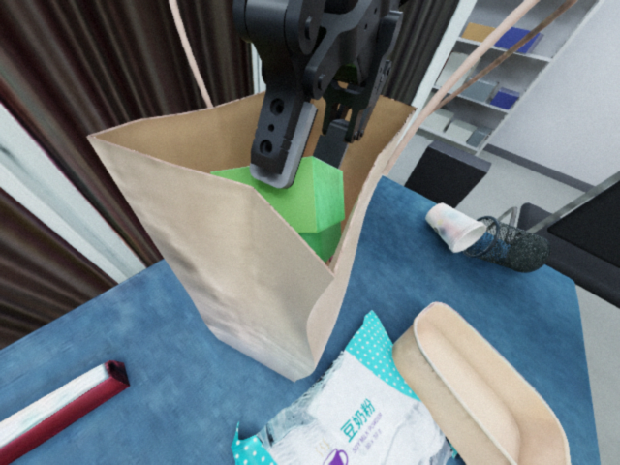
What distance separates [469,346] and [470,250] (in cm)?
23.6

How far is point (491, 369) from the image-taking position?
0.262 m

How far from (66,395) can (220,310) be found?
0.203 m

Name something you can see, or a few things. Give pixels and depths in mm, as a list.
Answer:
- brown paper bag [190, 220]: 87 mm
- white paper cup [444, 220]: 425 mm
- brown tray [475, 399]: 244 mm
- black mesh pen holder [542, 252]: 366 mm

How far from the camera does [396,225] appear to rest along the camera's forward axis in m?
0.461

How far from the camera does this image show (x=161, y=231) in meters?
0.095

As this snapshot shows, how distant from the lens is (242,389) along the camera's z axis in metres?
0.239

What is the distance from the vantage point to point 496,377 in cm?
25.9

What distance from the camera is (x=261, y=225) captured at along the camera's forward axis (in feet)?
0.283

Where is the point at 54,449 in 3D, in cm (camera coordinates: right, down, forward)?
(-23.9, 20.3, 19.2)

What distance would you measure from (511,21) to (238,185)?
103 millimetres

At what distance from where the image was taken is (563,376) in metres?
0.301

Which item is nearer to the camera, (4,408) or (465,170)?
(4,408)

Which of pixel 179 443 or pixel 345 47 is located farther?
pixel 179 443

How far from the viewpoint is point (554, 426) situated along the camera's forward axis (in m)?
0.216

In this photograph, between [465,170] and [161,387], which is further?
[465,170]

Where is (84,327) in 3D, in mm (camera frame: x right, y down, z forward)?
(-281, 119, 255)

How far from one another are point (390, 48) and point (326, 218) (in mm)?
102
